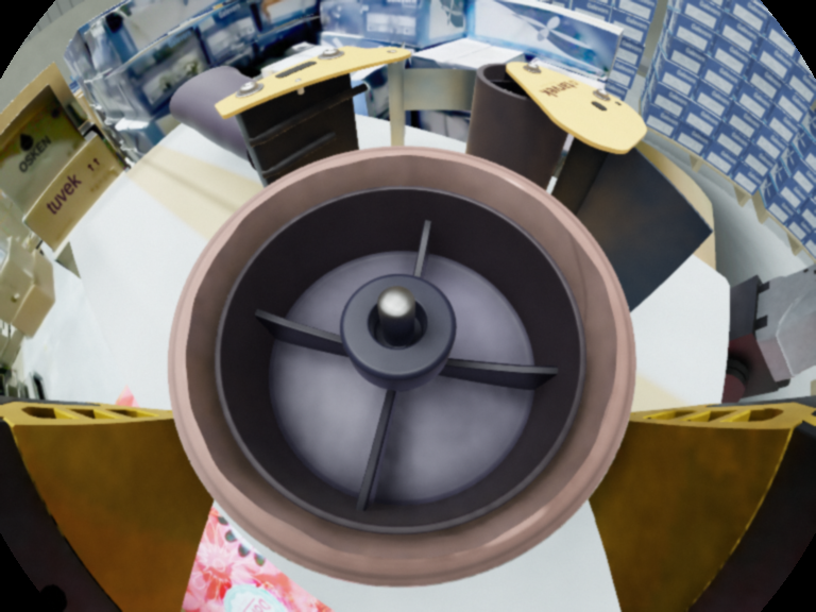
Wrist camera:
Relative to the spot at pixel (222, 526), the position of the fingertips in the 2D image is higher.
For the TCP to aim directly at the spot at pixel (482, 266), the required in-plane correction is 22 mm to the right and 44 mm up.
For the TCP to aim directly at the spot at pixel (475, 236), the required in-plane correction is 19 mm to the right and 51 mm up.
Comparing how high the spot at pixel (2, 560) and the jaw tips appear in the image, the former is lower.
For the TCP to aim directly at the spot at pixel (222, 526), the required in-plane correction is 180 mm to the left and 201 mm down.
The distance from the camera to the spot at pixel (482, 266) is 86 mm.
